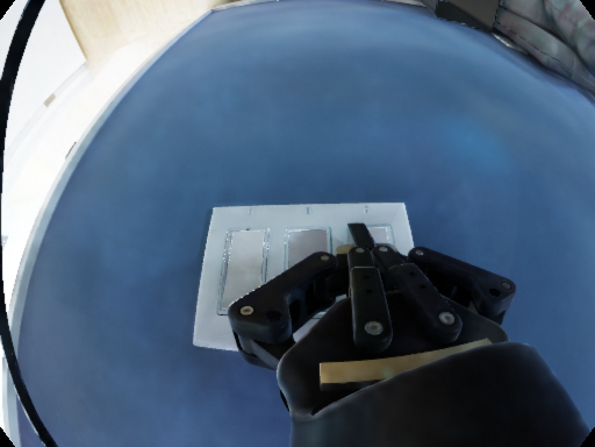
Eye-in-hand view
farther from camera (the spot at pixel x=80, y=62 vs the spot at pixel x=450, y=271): The spot at pixel x=80, y=62
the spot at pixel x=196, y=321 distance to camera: 6.1 in
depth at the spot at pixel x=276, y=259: 6.9 in
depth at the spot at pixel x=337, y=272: 4.5 in
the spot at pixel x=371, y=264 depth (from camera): 4.2 in
